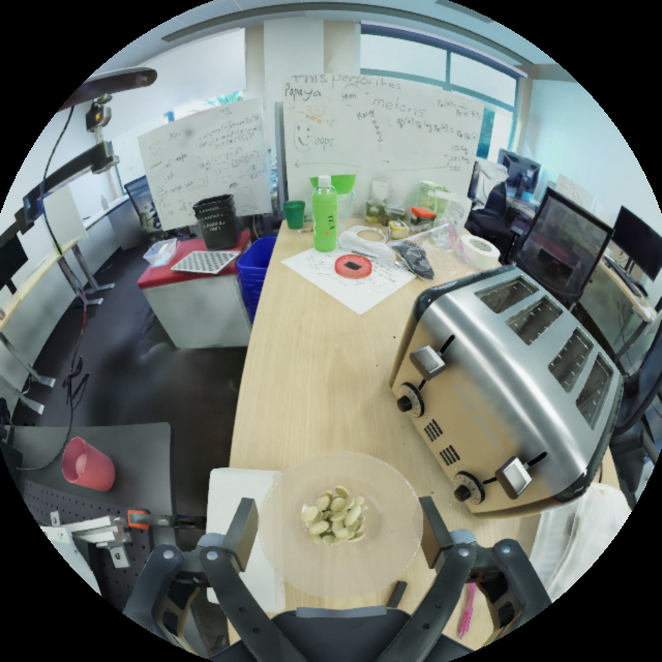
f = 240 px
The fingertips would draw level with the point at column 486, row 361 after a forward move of 7.1 centimetres.
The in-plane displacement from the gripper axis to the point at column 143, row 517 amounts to 25.3 centimetres left and 15.6 centimetres down.
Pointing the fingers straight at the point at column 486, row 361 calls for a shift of 13.3 centimetres right and 6.5 centimetres up.
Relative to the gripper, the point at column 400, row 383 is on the right.
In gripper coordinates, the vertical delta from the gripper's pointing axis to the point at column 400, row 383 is 0.9 centimetres up.
